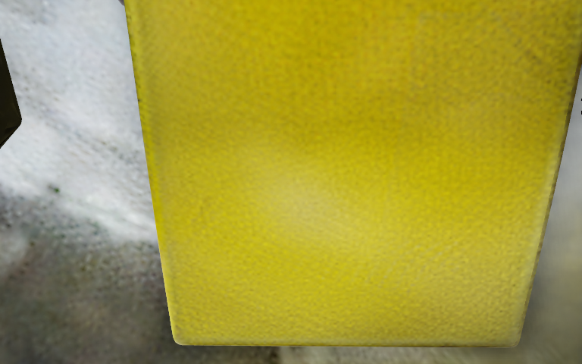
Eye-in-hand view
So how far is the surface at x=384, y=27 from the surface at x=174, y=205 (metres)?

0.049 m

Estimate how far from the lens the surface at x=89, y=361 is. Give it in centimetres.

14.3 cm

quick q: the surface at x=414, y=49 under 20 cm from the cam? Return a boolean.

true

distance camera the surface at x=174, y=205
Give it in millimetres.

110 mm

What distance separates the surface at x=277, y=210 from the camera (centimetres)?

11.0 cm

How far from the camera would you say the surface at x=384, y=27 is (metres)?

0.094 m

